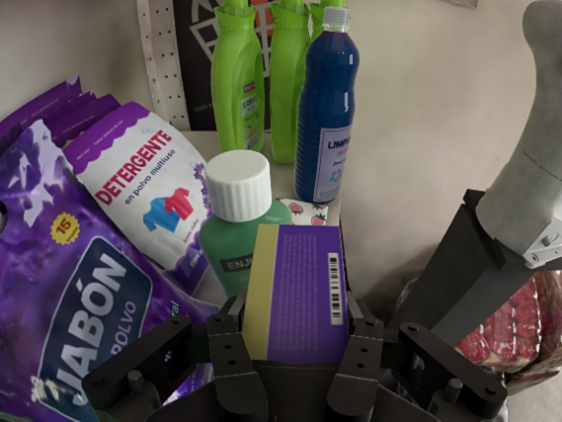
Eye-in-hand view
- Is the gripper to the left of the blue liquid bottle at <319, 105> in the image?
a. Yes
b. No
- a
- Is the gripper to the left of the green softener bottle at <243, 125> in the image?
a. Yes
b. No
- b
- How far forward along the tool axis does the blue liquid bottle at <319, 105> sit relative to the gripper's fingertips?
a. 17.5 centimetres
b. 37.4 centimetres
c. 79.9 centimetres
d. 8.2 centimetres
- a
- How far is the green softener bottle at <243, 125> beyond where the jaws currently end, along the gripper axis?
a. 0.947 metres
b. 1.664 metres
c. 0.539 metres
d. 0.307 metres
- d
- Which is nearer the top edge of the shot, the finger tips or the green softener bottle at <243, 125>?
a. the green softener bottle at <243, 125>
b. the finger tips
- a
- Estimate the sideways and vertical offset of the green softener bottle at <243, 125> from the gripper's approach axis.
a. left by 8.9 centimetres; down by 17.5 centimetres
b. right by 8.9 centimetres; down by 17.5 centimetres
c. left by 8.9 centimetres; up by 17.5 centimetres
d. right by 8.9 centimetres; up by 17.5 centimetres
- c
